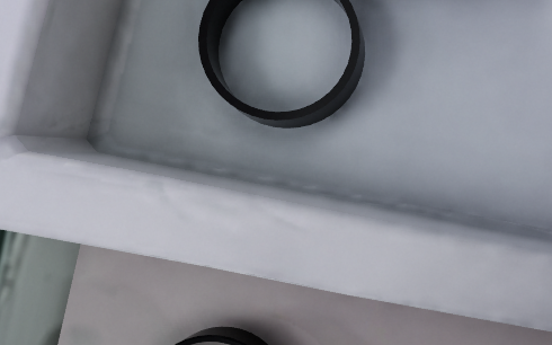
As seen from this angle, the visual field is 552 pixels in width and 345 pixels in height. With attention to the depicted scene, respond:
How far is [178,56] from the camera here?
0.13 meters

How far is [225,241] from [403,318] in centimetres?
7.0

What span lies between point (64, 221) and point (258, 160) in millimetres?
46

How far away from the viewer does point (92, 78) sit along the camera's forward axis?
0.435ft

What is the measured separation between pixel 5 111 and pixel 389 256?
9.1cm

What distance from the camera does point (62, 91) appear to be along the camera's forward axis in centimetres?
12.5

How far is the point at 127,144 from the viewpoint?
0.448 feet

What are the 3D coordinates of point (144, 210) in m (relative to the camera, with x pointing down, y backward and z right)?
(0.008, -0.104, -0.026)

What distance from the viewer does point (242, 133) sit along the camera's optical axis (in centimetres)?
12.8

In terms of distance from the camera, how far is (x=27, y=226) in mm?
111

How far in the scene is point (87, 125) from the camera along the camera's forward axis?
135 mm

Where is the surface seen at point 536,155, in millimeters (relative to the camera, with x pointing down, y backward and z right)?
(-5, -105, 73)

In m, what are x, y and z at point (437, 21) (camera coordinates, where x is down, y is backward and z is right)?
(-0.043, -0.114, 0.047)

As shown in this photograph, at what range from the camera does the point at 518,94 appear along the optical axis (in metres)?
0.11

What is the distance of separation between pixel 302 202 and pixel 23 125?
6.6cm

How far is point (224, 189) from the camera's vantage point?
103 mm
